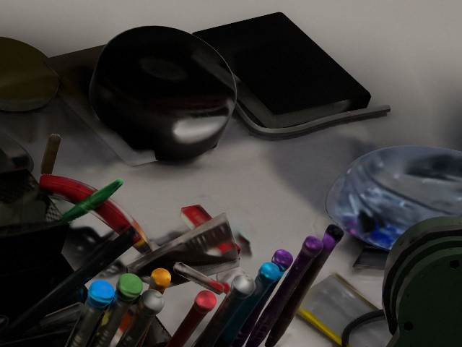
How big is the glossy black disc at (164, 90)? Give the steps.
True size ≈ 10.1 cm
Edge pixels: (102, 48), (224, 130)
Apparent size = √((224 − 102)² + (130 − 48)²) = 147 px
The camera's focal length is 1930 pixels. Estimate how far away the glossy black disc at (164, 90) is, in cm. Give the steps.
Depth = focal length × true size ÷ apparent size = 1930 × 10.1 ÷ 147 = 132.6 cm
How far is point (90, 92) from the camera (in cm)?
133.2
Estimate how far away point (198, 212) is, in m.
1.169
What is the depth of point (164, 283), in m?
0.998
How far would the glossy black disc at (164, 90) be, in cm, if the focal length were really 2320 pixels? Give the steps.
Depth = focal length × true size ÷ apparent size = 2320 × 10.1 ÷ 147 = 159.4 cm
